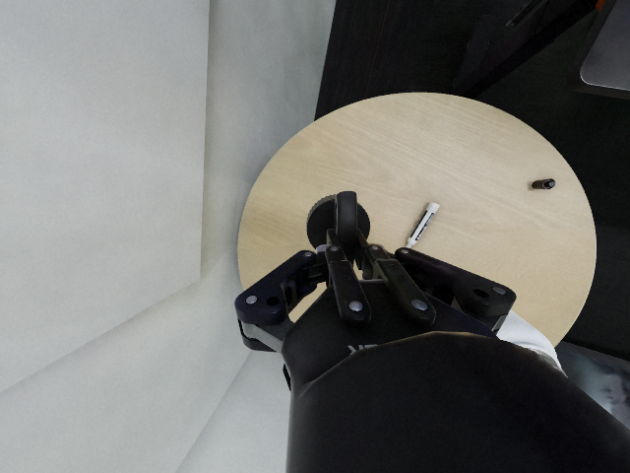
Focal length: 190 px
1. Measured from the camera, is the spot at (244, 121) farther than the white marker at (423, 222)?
yes
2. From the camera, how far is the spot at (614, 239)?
87.5 cm from the camera.
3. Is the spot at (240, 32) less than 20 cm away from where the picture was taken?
no
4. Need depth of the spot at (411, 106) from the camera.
About 35.3 cm.
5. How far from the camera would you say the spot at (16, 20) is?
The spot at (16, 20) sits about 13.6 cm away.
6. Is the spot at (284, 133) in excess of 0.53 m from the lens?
yes
